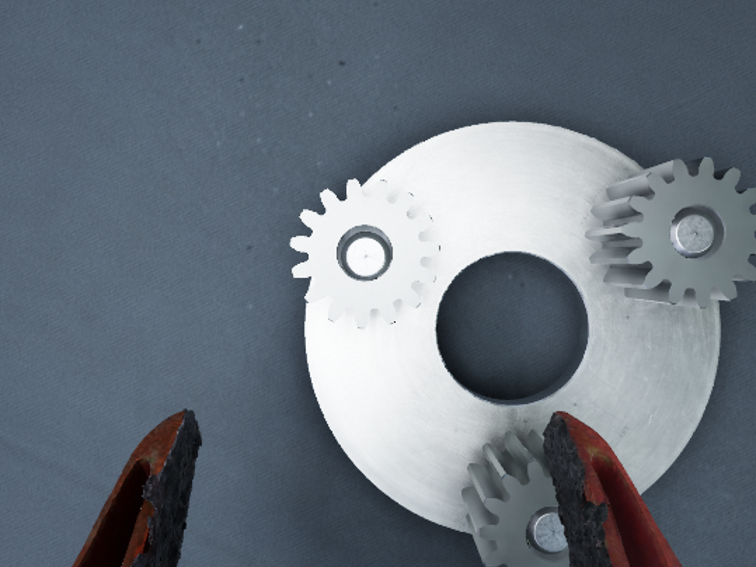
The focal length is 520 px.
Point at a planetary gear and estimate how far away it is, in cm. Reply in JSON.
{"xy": [644, 211], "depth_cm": 14.6}
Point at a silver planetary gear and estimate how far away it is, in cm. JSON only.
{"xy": [380, 291], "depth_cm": 14.6}
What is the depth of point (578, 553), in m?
0.087
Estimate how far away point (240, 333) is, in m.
0.180
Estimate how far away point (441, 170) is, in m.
0.173
